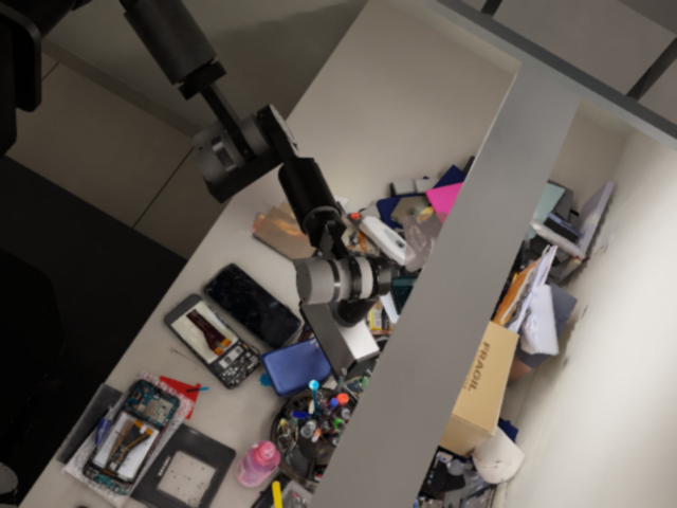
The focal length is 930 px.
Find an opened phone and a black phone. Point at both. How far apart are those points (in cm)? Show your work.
Opened phone: pixel (142, 410), depth ≈ 139.1 cm
Black phone: pixel (256, 298), depth ≈ 153.0 cm
Difference across the image ≈ 22.6 cm
Depth difference = 153.0 - 139.1 = 13.9 cm
Distance = sqrt(difference across the image^2 + depth difference^2) = sqrt(22.6^2 + 13.9^2) = 26.5 cm
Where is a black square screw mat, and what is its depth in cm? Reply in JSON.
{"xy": [188, 443], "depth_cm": 139.6}
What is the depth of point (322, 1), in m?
2.024
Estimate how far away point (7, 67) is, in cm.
122.4
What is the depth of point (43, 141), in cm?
248.8
